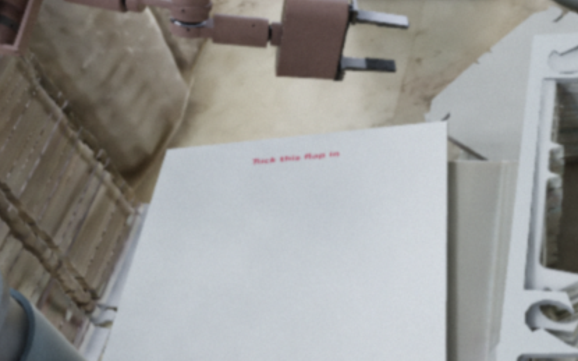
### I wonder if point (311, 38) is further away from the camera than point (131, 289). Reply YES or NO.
YES

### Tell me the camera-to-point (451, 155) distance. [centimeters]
197

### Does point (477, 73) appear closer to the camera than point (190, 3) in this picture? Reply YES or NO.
NO

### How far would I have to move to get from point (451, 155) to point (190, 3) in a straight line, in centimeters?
97

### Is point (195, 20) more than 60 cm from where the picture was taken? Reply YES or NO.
YES

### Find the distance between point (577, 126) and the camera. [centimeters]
89

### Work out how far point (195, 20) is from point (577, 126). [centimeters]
59

